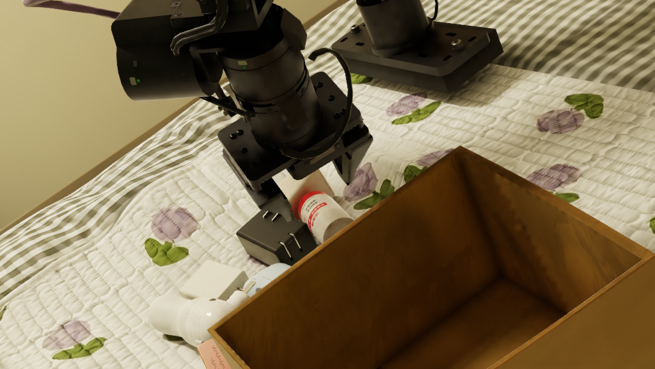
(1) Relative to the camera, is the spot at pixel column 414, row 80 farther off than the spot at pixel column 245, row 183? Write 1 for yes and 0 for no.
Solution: 1
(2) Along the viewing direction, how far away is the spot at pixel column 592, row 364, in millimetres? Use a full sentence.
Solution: From where the picture was taken, the spot at pixel column 592, row 364 is about 525 mm away.
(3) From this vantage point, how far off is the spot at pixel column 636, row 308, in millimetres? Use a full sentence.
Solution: The z-distance from the camera to the spot at pixel column 636, row 308 is 526 mm.
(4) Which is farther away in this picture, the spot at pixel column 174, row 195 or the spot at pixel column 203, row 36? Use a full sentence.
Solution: Of the spot at pixel column 174, row 195 and the spot at pixel column 203, row 36, the camera is farther from the spot at pixel column 174, row 195.
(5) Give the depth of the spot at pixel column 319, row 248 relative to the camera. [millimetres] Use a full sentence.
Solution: Seen from the camera, the spot at pixel column 319, row 248 lies at a depth of 642 mm.
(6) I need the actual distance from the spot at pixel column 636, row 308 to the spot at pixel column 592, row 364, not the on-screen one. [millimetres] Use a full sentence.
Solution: A straight line from the spot at pixel column 636, row 308 to the spot at pixel column 592, row 364 would be 40 mm long.
